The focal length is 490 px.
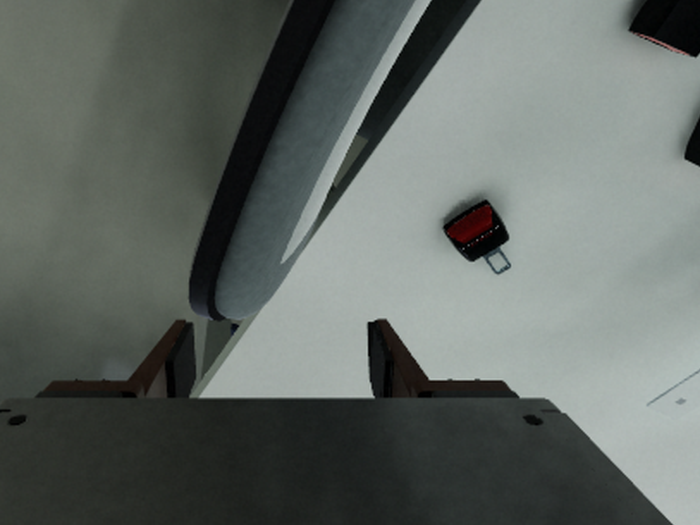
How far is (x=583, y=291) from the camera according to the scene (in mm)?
603

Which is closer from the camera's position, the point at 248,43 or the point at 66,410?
the point at 66,410

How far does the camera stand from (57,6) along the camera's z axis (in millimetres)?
945

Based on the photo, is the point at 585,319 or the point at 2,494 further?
the point at 585,319

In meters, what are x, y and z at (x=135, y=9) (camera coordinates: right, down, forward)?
(-0.451, -0.528, 0.976)

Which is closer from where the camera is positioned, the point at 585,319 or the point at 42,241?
the point at 585,319

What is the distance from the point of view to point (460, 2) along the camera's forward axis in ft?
2.148

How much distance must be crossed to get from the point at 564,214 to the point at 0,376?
177.0 cm

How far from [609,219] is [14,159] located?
124.5 cm

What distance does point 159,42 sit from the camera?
1021 millimetres

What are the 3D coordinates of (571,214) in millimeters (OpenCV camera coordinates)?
(222, -49, 532)

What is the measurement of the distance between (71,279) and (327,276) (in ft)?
3.719

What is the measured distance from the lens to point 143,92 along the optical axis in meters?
1.076

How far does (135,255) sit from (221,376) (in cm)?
87.2

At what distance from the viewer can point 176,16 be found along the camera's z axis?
3.277 feet

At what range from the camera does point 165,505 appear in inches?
3.44

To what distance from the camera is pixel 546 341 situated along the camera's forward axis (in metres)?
0.648

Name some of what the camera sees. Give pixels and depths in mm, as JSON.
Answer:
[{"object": "black seat belt buckle", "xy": [666, 14], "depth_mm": 393}]
